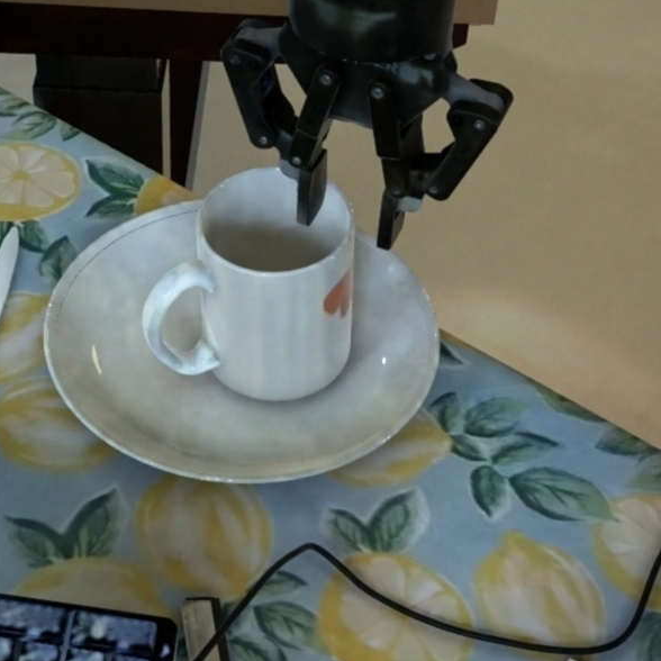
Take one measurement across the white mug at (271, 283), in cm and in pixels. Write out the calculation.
True span ≈ 9.3 cm
Edge pixels: (185, 262), (351, 303)
Span in pixels = √((351 - 185)² + (303 - 262)²) = 171 px
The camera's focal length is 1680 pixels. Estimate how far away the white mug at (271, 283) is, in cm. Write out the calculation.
Depth = focal length · true span / span in pixels = 1680 · 9.3 / 171 = 91.4 cm
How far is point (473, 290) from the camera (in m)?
2.056
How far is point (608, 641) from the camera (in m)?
0.821
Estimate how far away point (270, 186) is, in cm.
91.2
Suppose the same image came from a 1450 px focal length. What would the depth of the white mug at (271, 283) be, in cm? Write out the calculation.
Depth = focal length · true span / span in pixels = 1450 · 9.3 / 171 = 78.9 cm
